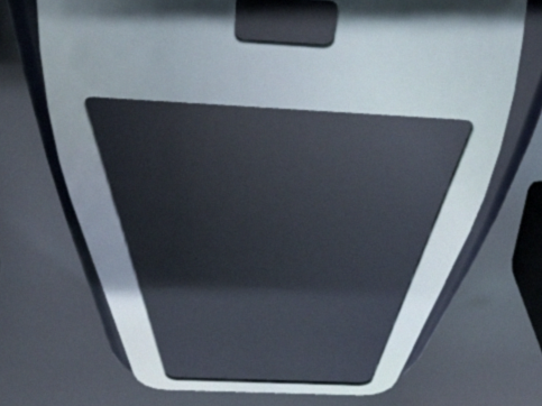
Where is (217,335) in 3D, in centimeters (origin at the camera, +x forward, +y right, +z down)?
(10.0, -0.8, 2.1)

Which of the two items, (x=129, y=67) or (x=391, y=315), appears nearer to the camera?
(x=129, y=67)

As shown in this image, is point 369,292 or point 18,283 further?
point 18,283

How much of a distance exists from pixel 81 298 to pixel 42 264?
13 mm

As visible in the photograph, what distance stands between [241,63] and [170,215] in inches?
0.99

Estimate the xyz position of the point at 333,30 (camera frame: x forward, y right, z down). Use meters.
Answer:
(0.062, 0.006, -0.017)

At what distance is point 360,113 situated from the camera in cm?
7.0

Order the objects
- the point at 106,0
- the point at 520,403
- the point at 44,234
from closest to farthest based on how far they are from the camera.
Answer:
the point at 106,0 < the point at 44,234 < the point at 520,403

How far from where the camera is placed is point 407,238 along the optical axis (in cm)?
8.4

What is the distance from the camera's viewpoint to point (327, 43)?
0.063 metres

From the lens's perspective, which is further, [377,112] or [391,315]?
[391,315]

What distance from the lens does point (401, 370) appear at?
0.347ft

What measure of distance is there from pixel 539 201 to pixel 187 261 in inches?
1.84

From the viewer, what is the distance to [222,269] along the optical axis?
8.8 centimetres

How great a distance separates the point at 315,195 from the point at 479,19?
28 millimetres

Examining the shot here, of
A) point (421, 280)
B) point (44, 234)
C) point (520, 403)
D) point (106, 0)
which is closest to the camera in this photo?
point (106, 0)

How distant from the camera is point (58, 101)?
2.64 inches

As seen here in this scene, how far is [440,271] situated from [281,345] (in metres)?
0.029

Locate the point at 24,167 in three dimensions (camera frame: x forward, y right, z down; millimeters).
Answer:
(111, -44, -6)

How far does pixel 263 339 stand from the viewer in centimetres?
10.1

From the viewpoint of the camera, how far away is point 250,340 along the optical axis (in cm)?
10.1

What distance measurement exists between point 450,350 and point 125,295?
0.095 meters

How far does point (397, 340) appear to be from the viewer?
0.326 ft
